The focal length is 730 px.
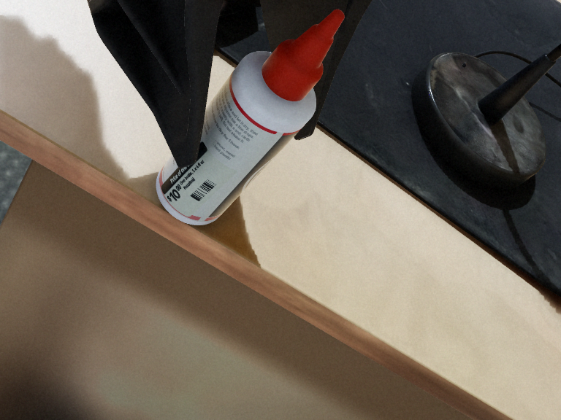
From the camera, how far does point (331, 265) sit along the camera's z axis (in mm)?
432

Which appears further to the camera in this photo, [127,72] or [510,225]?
[510,225]

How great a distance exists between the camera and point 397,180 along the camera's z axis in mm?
499

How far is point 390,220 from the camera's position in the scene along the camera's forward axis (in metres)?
0.479

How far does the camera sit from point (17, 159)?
1.236 meters

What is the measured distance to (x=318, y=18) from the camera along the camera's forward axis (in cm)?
35.8

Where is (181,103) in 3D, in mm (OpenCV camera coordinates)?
(-43, -47, 317)

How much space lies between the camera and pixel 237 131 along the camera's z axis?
1.084ft

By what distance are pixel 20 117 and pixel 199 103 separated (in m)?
0.116

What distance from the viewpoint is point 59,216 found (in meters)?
0.435

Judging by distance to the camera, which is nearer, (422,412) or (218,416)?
(422,412)

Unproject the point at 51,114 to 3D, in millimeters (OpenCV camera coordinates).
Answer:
(-121, -51, 382)

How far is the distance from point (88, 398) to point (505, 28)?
0.512 metres

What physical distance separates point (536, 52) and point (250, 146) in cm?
46.9

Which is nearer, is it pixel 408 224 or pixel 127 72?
pixel 127 72

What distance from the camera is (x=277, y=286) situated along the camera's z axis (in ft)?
1.348

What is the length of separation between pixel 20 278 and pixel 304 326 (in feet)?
0.663
